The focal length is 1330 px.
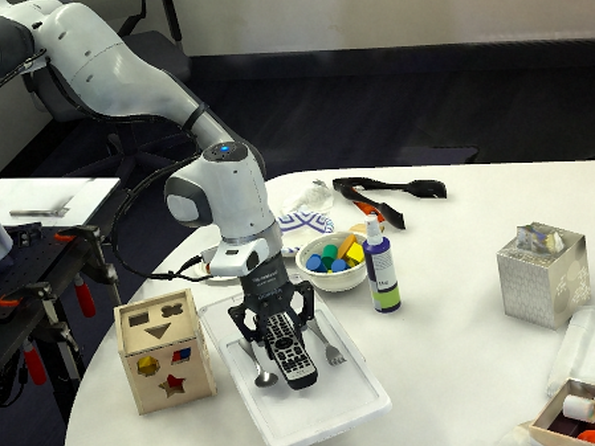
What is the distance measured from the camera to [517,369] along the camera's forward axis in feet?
7.25

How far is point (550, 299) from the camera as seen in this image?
2248 mm

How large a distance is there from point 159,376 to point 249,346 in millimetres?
185

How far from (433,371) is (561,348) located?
0.710ft

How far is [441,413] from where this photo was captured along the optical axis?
215.3 centimetres

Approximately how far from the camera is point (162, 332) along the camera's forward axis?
2.39 m

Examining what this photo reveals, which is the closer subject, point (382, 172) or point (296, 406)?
point (296, 406)

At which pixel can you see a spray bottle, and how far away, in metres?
[379, 246], 2.359 metres

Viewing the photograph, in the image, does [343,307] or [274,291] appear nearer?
[274,291]

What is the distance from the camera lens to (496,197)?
2.70 m

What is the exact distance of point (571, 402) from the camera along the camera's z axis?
2.01 m

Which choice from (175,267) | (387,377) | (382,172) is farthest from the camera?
(382,172)

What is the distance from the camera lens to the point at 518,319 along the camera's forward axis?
233.0 cm

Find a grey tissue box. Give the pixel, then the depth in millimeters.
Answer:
(543, 260), 2238 millimeters

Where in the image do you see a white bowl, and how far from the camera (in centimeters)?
[327, 281], 248.7 centimeters

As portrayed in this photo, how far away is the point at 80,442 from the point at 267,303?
0.45m

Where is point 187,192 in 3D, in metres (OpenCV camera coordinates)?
(-0.168, -0.046, 2.029)

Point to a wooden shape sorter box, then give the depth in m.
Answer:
(170, 322), 2.301 m

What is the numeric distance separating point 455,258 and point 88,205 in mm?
743

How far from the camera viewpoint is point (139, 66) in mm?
2090

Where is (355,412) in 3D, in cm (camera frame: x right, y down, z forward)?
(8.7, 28.4, 199.5)
